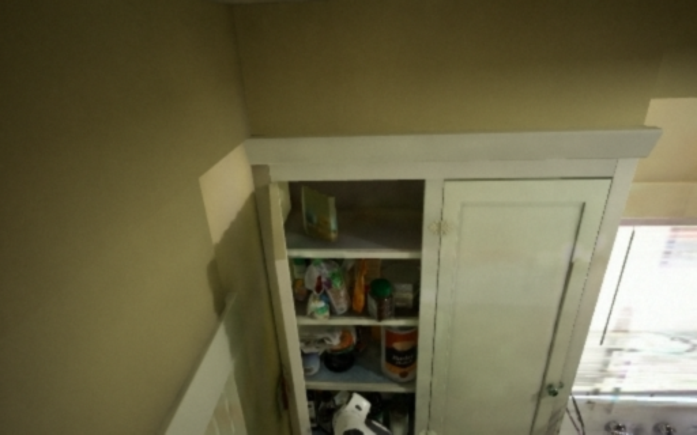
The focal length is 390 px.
distance camera the open cabinet door located at 281,264
Measure in centimetres. Format: JSON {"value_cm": 68.0}
Of the spot at pixel 241,169 and the package located at 316,214, which has the smaller depth? Format: JSON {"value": "spot at pixel 241,169"}
Camera distance of the closed cabinet door located at 526,226? Measure in centimetres. Format: JSON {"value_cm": 103.0}
What's the camera's distance to the spot at pixel 449,366? Measure in centimetres. Format: JSON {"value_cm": 126.3}
distance from camera to the spot at pixel 383,427? Measure in centimetres. Format: JSON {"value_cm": 113.8}
Estimate how far from the lens the spot at pixel 686,63 is. Measure in centimetres. Format: JSON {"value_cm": 114.5}
